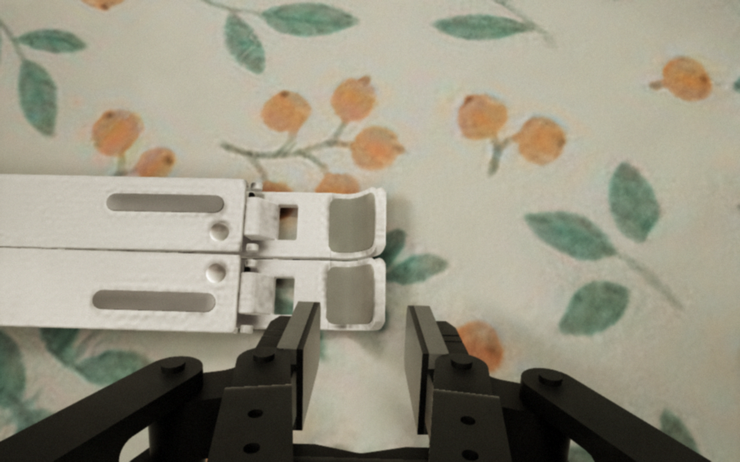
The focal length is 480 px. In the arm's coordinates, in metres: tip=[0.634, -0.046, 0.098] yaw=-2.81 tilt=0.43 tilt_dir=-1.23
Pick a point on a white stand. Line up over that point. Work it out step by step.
White stand: pixel (54, 242)
Spot straight below the gripper: (362, 341)
Gap right in the picture ≈ -0.122 m
Gap up in the picture ≈ 0.033 m
Picture right, in the arm's axes = (cos(yaw), sin(yaw)) = (cos(-2.81), sin(-2.81)) = (-0.946, -0.326)
Picture up, in the arm's axes = (-sin(yaw), cos(yaw)) = (0.326, -0.946)
Move = gap right × picture right + gap up × picture up = -0.122 × (-0.946, -0.326) + 0.033 × (0.326, -0.946) = (0.126, 0.009) m
Goal = tip + move = (0.634, -0.046) + (0.126, 0.009) = (0.760, -0.037) m
Distance to move = √(0.126² + 0.009²) = 0.126 m
Lined up before the move (within 0.02 m)? 0.126 ≥ 0.02, so no
